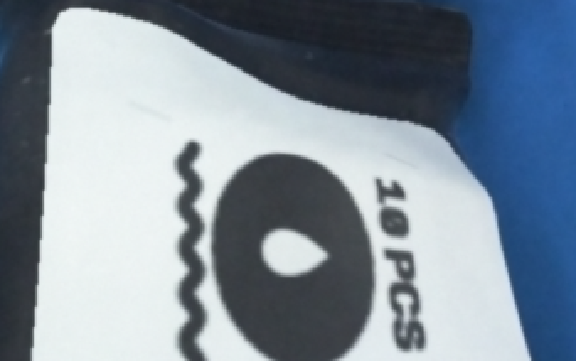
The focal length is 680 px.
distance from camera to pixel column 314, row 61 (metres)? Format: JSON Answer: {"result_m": 0.106}
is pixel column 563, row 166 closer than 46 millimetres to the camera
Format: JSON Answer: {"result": false}
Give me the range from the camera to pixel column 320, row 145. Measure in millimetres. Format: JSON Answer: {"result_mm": 81}
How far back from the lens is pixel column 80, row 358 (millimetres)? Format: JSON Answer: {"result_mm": 61}
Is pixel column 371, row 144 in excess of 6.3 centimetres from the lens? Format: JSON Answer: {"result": true}
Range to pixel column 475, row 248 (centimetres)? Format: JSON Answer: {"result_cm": 8.4}
